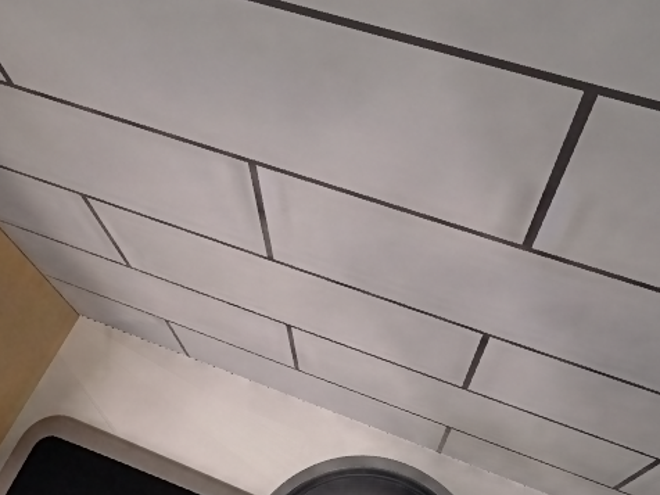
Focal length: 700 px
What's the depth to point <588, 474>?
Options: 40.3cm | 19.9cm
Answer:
19.9cm
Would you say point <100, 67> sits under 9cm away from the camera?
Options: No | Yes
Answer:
No
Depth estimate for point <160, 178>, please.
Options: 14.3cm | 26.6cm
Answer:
14.3cm
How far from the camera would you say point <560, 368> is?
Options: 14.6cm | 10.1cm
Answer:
14.6cm
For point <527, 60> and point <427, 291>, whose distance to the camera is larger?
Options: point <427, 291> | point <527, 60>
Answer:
point <427, 291>
